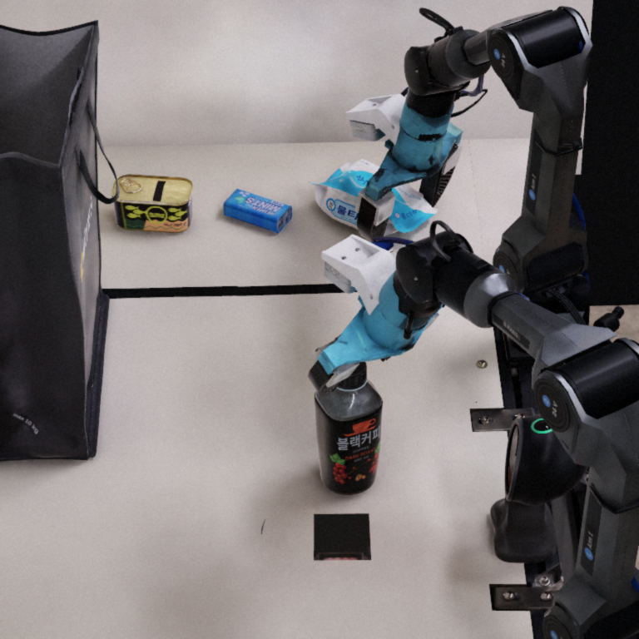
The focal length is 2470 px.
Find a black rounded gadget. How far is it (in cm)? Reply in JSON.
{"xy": [532, 541], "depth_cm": 263.6}
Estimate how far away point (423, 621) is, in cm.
257.4
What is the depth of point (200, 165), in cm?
320.1
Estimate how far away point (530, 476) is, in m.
2.56
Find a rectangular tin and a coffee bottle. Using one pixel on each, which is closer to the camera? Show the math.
Rectangular tin: at (141, 208), depth ≈ 306.5 cm
Coffee bottle: at (339, 463), depth ≈ 268.0 cm
Compare the depths: 268.0 < 306.5
Closer: coffee bottle
